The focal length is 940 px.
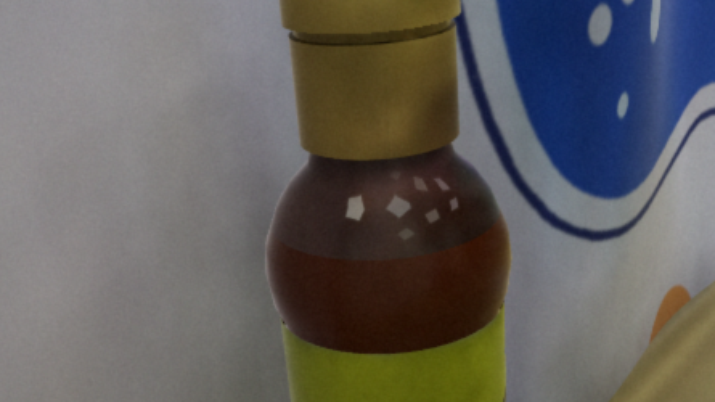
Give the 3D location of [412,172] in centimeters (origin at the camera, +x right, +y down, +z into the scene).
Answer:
(1.0, -0.5, 17.3)

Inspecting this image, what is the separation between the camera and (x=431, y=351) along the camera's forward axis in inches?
6.92

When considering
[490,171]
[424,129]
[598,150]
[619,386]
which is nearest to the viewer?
[424,129]

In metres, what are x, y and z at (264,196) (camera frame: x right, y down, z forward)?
(-0.022, -0.001, 0.226)

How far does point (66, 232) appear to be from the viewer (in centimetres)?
18.8

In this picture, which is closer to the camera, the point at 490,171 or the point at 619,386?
the point at 490,171

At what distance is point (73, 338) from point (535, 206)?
0.160m

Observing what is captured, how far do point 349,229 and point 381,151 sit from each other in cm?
1.5

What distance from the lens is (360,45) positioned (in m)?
0.163

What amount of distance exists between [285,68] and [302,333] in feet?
0.243

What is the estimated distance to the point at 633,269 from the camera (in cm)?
36.8

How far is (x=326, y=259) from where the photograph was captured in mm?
172

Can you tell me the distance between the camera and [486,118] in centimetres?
28.0

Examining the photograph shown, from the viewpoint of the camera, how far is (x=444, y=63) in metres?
0.170

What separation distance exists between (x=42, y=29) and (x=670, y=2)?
26.7 centimetres

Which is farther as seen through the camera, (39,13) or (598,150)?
(598,150)

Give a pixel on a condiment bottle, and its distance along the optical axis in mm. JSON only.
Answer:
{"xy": [399, 362], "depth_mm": 175}

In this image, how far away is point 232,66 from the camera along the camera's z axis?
0.214 metres
